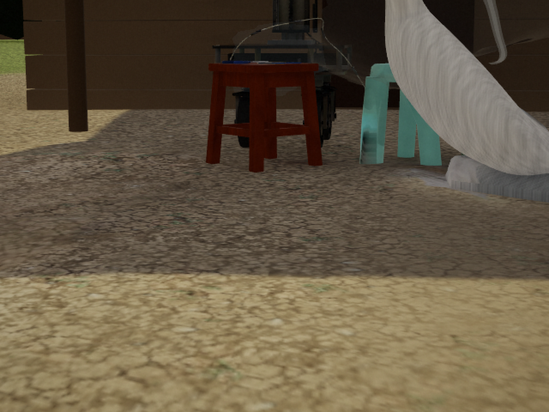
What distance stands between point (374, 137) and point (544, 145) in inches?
29.46

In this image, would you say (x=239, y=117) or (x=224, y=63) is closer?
(x=224, y=63)

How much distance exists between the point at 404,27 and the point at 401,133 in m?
0.831

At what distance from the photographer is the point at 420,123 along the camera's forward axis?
10.461 ft

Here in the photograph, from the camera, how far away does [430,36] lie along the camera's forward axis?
2.697 metres

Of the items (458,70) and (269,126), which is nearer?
(458,70)

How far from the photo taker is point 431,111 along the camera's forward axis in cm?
271.5

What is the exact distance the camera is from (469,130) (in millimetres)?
2647

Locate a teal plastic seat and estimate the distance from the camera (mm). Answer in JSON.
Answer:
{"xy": [376, 123], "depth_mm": 3293}

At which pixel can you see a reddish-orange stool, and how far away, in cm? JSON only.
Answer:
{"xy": [259, 86], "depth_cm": 316.7}

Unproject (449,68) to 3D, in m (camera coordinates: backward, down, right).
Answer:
(-2.650, -0.357, 0.452)

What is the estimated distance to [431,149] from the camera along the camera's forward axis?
319.4cm

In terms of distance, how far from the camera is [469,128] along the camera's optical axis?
264.3 cm

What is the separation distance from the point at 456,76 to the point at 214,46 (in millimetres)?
1202

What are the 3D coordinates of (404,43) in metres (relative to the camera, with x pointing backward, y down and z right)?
(-2.730, -0.434, 0.347)

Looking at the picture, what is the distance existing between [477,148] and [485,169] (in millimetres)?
136

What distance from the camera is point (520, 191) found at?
2.648 metres

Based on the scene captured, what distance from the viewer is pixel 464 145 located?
8.857ft

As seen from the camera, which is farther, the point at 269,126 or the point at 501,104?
the point at 269,126
